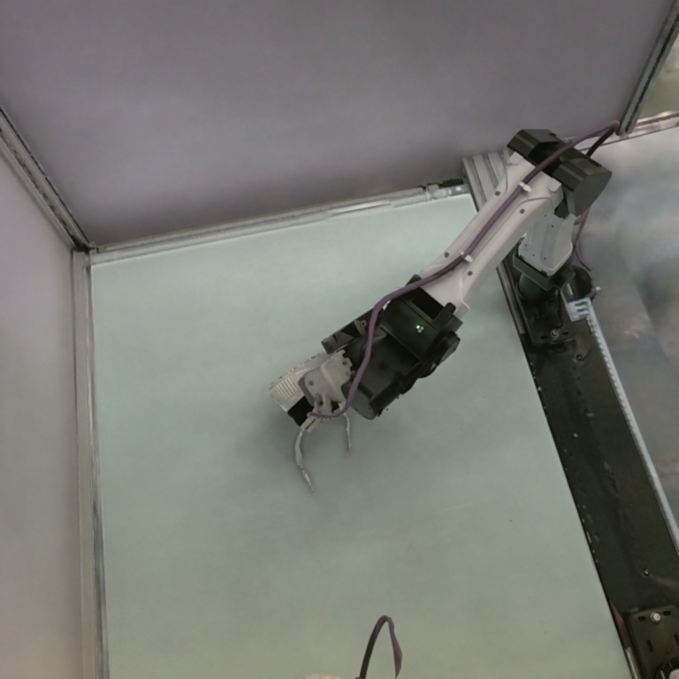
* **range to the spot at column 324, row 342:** 95.9 cm
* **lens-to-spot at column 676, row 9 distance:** 110.5 cm
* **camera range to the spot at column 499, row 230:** 78.5 cm
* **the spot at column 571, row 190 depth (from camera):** 76.0 cm
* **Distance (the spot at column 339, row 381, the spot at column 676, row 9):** 78.2 cm
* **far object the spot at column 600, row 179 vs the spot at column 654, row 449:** The spot at column 654, row 449
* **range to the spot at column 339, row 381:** 93.4 cm
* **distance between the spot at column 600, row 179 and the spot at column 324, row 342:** 39.3 cm
